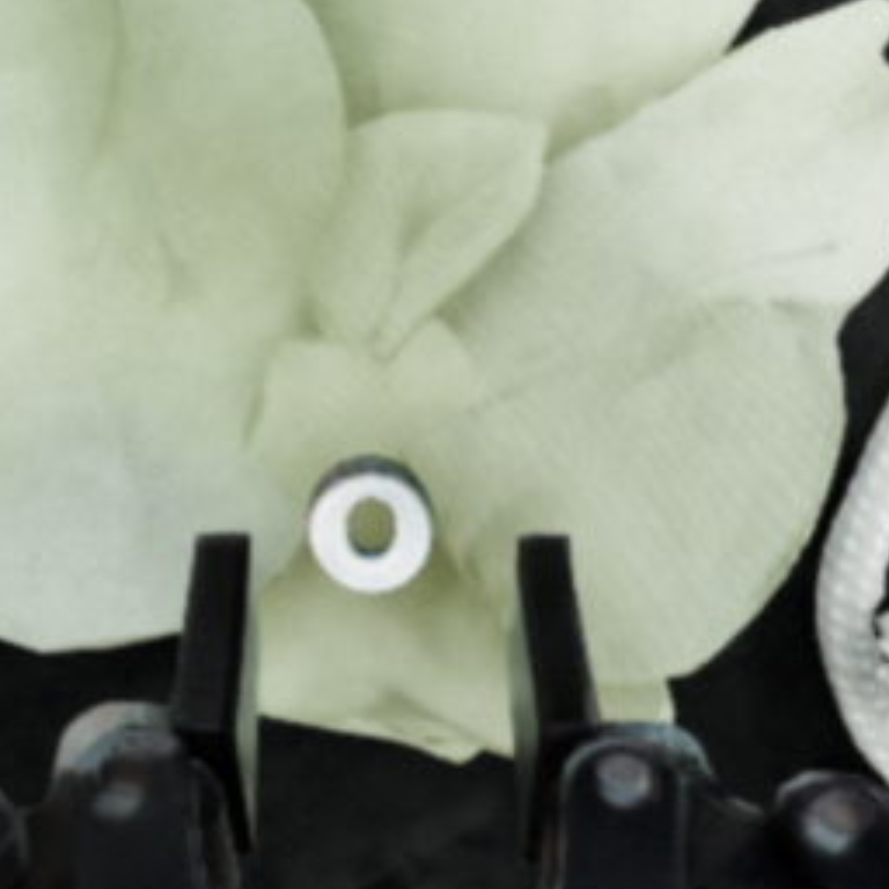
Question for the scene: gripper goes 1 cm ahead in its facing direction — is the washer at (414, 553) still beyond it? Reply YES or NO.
YES
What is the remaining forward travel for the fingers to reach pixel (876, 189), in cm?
7.6 cm
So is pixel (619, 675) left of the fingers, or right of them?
right
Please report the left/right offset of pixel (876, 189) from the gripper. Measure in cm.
right: 8.6 cm
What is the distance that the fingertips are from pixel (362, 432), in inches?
1.9 in
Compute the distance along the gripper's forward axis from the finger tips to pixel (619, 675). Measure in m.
0.013 m
